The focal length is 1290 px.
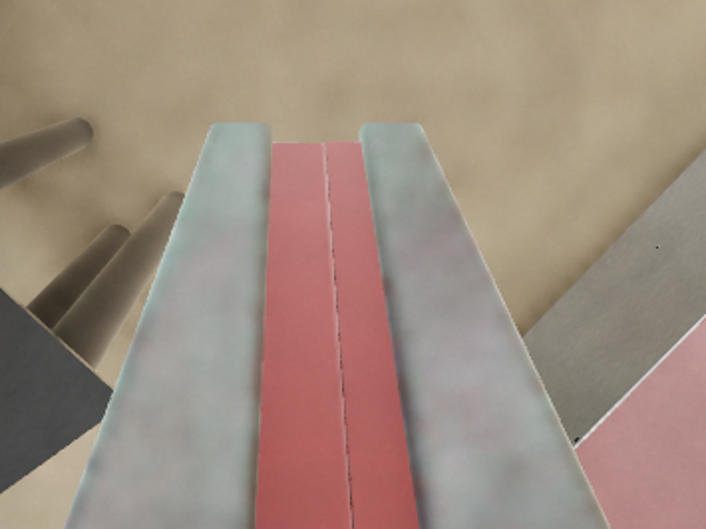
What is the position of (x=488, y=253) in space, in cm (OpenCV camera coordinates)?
(11.3, -0.9, 108.6)

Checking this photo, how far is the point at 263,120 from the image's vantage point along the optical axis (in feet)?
3.475

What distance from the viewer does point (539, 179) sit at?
3.535 ft

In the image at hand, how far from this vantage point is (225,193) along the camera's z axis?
63mm

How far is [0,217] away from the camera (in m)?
1.062

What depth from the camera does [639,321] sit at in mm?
869

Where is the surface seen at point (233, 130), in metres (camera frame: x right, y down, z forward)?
(-0.007, -0.007, 0.072)

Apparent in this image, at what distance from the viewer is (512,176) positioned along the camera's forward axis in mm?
1076

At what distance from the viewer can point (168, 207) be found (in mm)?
962

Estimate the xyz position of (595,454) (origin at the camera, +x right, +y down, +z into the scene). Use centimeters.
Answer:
(15.1, 11.8, 80.2)

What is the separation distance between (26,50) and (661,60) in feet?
1.689

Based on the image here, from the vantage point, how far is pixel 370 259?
2.26 inches

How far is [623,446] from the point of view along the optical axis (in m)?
0.802
